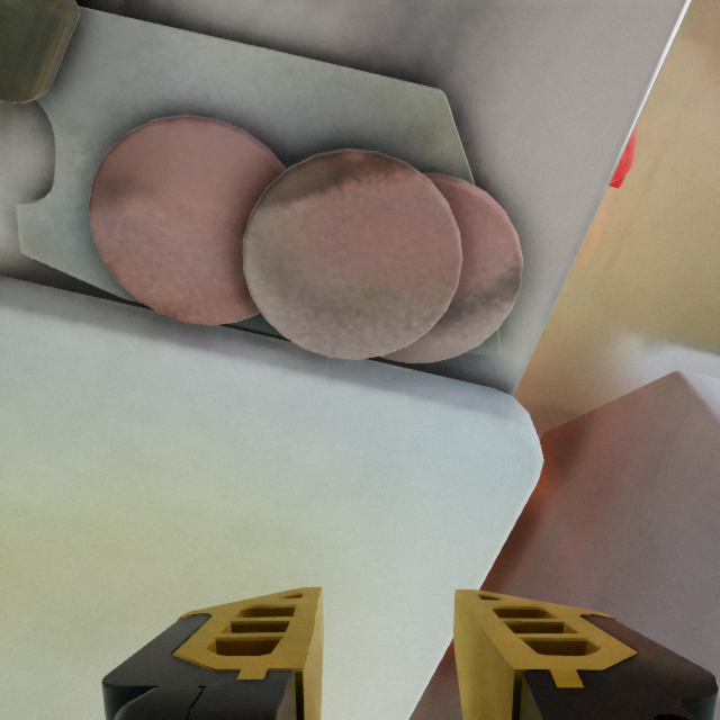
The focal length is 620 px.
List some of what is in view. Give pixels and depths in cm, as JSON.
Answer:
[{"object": "sausage slice", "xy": [313, 241], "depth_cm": 17.4}]

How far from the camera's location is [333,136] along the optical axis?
0.568 feet

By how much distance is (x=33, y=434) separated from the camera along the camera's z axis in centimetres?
20.9

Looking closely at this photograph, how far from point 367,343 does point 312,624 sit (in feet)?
0.319

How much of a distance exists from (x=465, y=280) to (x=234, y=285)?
70mm

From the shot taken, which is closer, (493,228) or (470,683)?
(470,683)

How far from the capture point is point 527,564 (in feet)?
2.645

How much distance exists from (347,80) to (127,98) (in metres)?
0.059

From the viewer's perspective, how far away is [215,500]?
222 millimetres

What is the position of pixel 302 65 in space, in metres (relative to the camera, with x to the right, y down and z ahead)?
(-0.015, -0.077, 0.164)

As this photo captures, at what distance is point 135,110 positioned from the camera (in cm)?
17.0

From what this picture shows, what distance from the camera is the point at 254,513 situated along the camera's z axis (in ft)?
0.737

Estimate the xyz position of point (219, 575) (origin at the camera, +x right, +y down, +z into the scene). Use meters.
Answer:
(-0.054, 0.083, 0.241)

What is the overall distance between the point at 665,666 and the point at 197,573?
0.190 m

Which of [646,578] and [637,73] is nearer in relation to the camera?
[637,73]

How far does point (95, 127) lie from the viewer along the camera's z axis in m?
0.172

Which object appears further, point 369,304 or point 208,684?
point 369,304

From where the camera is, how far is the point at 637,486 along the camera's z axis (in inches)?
24.06
